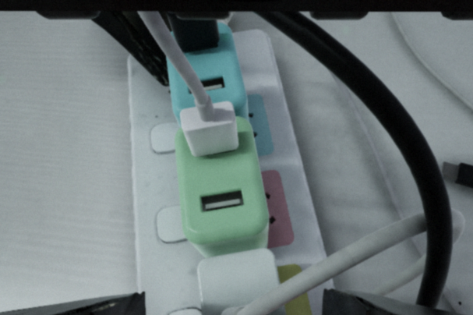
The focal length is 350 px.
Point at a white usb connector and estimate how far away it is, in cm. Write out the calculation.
Position in the image: (207, 137)
Opposite edges: (184, 133), (236, 124)
Apparent size = √((236 − 184)² + (133 − 124)²) = 53 px
Physical size ≈ 1.4 cm
Depth = focal length × physical size ÷ apparent size = 350 × 1.4 ÷ 53 = 9.2 cm
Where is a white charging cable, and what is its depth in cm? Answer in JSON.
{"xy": [168, 44], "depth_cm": 6.3}
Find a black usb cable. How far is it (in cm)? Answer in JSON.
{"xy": [442, 229], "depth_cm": 5.1}
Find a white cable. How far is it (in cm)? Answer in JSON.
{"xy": [359, 249], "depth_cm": 5.1}
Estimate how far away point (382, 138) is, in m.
0.193
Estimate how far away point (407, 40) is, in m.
0.215
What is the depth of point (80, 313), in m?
0.058
